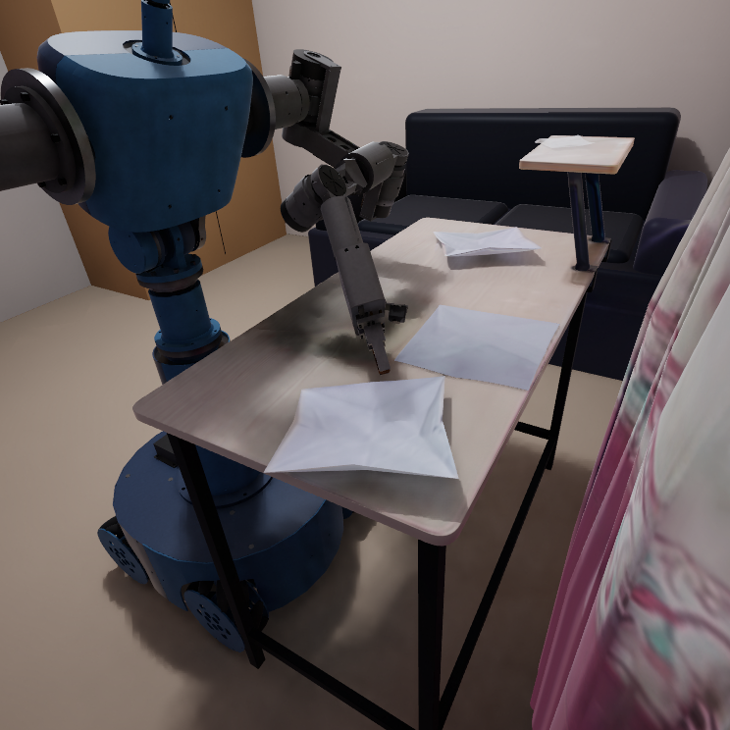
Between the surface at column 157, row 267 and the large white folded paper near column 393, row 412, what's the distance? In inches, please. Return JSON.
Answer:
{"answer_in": 23.3}
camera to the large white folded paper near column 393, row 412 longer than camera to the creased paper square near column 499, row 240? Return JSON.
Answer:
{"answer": false}
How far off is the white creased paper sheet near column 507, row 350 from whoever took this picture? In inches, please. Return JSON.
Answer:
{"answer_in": 30.3}
